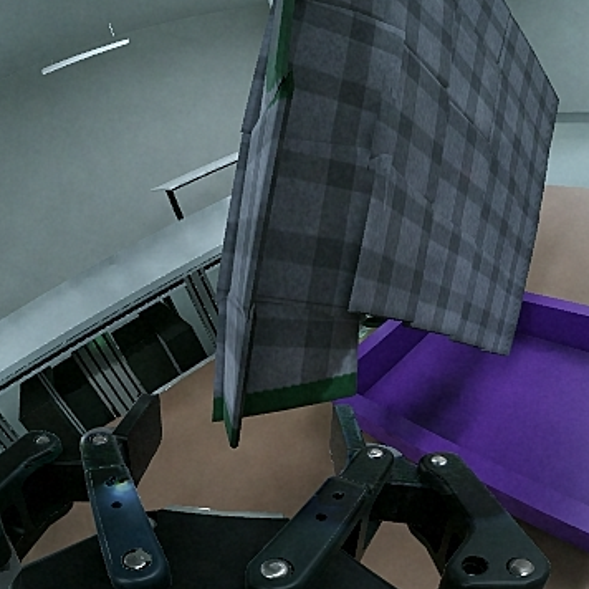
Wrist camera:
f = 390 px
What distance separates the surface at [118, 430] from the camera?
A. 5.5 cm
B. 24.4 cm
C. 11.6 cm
C.
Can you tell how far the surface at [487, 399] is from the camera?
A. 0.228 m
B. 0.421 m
B.
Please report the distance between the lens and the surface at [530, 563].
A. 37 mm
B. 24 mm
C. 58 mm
C.
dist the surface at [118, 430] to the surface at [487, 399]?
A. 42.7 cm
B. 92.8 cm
A.
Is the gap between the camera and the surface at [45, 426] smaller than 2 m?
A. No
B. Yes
B.
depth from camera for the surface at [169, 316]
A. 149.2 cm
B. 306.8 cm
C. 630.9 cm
A.
